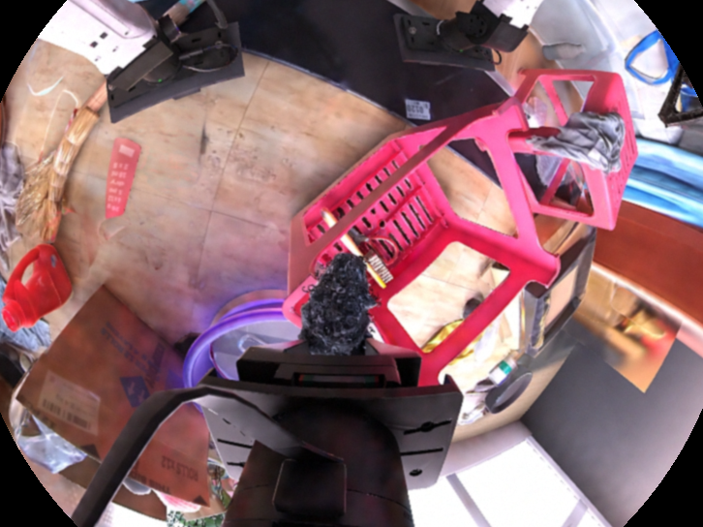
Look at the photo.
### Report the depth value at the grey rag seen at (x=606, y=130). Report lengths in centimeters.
26.5 cm.

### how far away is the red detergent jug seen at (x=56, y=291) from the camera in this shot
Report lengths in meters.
0.310 m.

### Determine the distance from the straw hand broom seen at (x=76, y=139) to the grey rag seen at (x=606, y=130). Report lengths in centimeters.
95.5 cm.

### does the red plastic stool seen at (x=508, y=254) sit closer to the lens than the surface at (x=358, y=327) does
No.

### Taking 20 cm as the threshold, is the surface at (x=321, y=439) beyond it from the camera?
No.

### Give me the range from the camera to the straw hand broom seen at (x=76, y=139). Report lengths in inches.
9.8 in.

